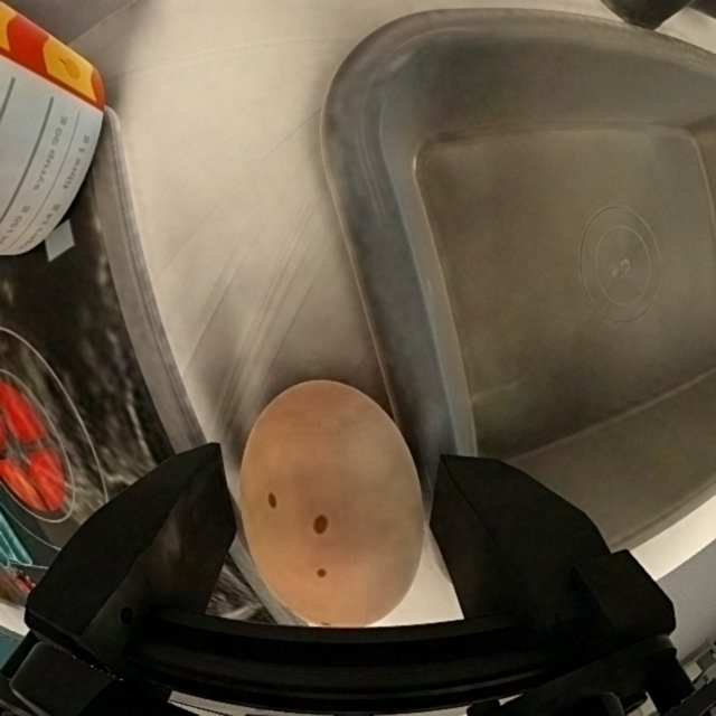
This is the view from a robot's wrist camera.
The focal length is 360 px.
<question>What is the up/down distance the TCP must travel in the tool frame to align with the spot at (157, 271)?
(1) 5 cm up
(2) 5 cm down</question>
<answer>1</answer>
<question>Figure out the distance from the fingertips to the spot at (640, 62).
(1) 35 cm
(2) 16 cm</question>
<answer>2</answer>
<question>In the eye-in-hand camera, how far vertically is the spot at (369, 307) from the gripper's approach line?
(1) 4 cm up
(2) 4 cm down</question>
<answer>1</answer>
